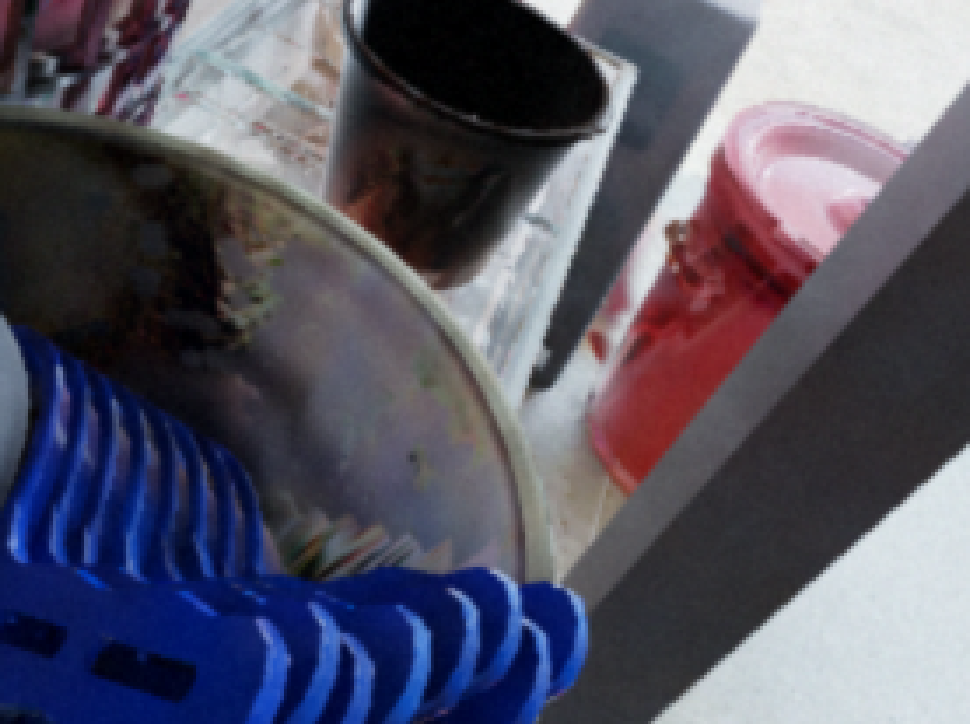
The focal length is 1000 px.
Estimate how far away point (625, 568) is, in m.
1.03
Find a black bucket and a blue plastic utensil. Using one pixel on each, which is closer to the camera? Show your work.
Black bucket: pixel (432, 141), depth ~ 80.0 cm
Blue plastic utensil: pixel (64, 697), depth ~ 17.5 cm
Depths: 17.5 < 80.0
Answer: blue plastic utensil
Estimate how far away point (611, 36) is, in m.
1.51
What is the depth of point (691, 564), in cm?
98.5
